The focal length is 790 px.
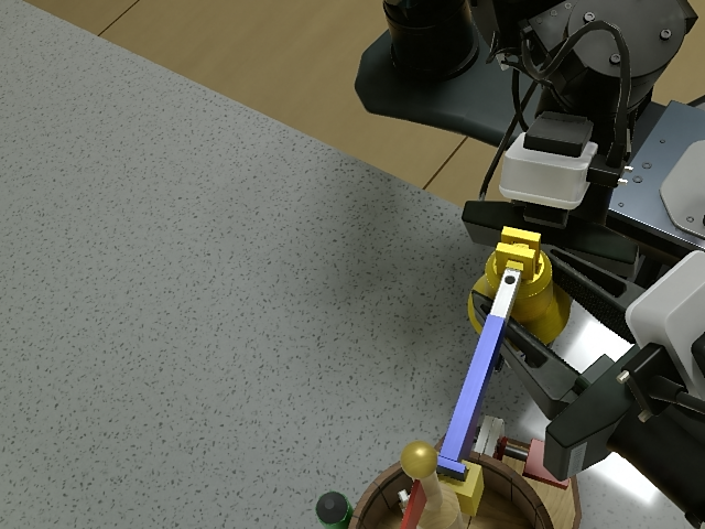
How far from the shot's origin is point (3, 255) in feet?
2.49

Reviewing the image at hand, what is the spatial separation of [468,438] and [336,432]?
0.919 ft

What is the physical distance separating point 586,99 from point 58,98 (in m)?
0.63

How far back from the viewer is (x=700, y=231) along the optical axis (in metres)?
0.67

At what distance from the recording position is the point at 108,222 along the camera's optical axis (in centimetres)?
75.8

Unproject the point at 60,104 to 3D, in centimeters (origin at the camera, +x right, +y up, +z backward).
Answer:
(-31.7, 17.4, -86.0)

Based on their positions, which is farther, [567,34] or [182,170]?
[182,170]

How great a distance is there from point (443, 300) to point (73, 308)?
331 millimetres

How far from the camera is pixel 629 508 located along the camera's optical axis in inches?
21.24

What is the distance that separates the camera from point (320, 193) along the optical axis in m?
0.73

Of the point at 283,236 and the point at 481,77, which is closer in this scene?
the point at 283,236

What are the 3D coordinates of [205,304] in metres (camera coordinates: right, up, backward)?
(-0.128, -0.035, -0.688)

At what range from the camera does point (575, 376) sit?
14.19 inches

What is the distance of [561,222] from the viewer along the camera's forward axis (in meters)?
0.45

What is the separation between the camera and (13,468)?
63.7cm

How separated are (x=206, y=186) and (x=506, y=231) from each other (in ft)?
1.45

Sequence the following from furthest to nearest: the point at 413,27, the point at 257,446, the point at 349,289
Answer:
1. the point at 413,27
2. the point at 349,289
3. the point at 257,446
